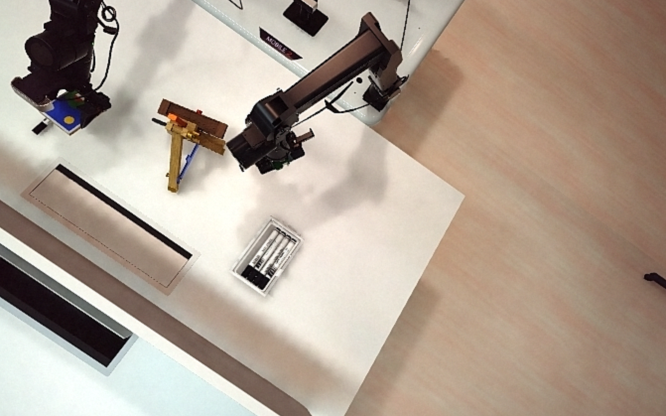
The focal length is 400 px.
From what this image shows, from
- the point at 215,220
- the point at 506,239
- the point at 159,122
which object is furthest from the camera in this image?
the point at 506,239

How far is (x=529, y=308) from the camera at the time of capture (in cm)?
192.3

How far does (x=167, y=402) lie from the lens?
0.858m

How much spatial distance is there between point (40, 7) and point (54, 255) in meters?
0.739

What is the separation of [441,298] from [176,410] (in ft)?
4.215

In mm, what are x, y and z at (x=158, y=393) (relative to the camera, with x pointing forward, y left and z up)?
(858, 374, -397)

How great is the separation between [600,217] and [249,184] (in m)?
1.996

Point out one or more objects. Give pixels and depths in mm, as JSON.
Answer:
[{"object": "beige rectangular panel", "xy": [107, 226], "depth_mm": 911}, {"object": "wooden leg", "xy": [171, 187], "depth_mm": 941}, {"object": "clear box", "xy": [234, 269], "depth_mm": 925}]

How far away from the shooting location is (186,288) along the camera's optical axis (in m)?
0.919

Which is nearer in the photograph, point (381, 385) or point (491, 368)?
point (381, 385)

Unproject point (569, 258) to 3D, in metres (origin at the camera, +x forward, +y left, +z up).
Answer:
(2.035, -1.201, -0.256)

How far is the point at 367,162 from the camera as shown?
3.582ft

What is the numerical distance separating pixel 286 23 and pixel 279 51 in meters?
0.093

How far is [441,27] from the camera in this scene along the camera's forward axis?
4.130 feet

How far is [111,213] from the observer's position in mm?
919

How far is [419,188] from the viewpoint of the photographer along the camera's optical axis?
1108 mm

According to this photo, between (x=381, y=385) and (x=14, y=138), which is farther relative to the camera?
(x=381, y=385)

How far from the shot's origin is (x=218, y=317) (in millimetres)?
920
